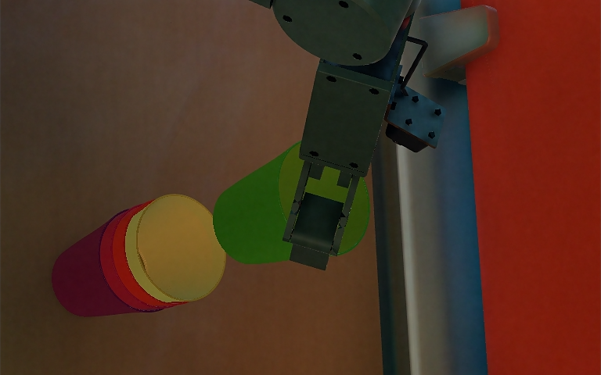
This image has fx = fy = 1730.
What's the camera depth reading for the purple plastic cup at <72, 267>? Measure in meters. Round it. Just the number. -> 1.3
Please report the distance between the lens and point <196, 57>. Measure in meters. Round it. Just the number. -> 1.4
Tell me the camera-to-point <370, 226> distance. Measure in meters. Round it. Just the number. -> 1.5
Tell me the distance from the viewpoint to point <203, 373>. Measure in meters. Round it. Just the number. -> 1.4
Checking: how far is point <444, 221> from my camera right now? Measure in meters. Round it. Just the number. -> 1.5
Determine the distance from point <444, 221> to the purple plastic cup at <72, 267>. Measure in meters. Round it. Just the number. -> 0.4
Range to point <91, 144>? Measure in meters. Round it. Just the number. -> 1.3
